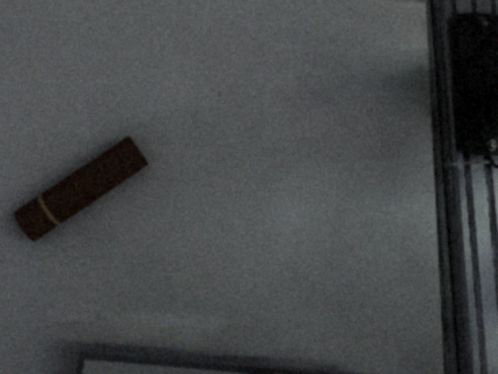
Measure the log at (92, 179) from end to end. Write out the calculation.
Actual size ≈ 13.4 cm
Endpoints: (45, 212), (139, 149)
Size in the image = √((139 - 45)² + (212 - 149)²) = 113 px
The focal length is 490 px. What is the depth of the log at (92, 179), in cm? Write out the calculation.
Distance = focal length × actual size / size in the image = 490 × 13.4 / 113 = 58.1 cm
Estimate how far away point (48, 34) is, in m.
0.669
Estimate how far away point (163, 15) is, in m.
0.684
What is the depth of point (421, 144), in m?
0.681
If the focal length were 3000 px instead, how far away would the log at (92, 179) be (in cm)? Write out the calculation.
Distance = focal length × actual size / size in the image = 3000 × 13.4 / 113 = 355.8 cm
